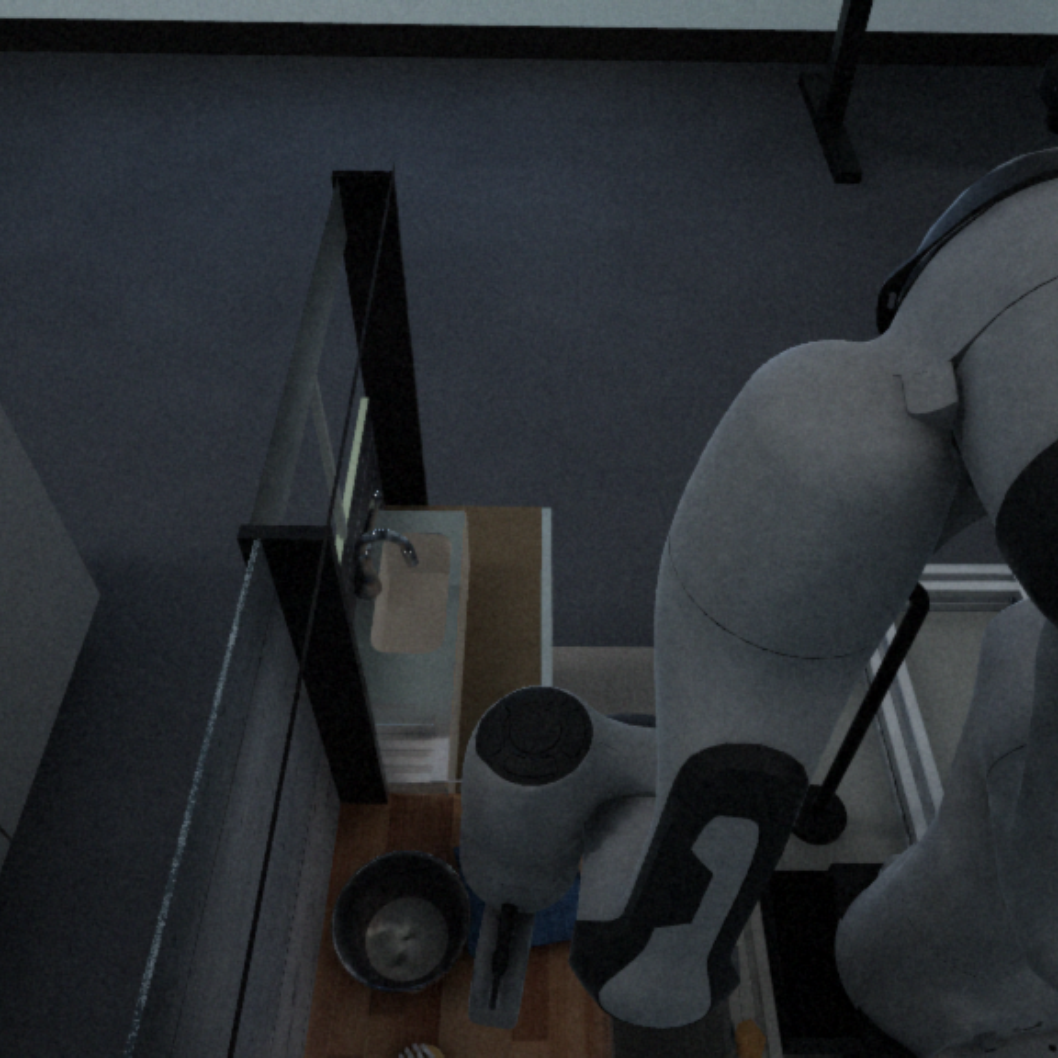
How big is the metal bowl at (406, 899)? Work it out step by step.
Physical size ≈ 11.5 cm
Edge pixels: (350, 973), (453, 870)
Apparent size = √((453 - 350)² + (973 - 870)²) = 146 px
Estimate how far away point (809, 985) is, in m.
0.849
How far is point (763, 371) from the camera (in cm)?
40.3
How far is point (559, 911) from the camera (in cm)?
88.1
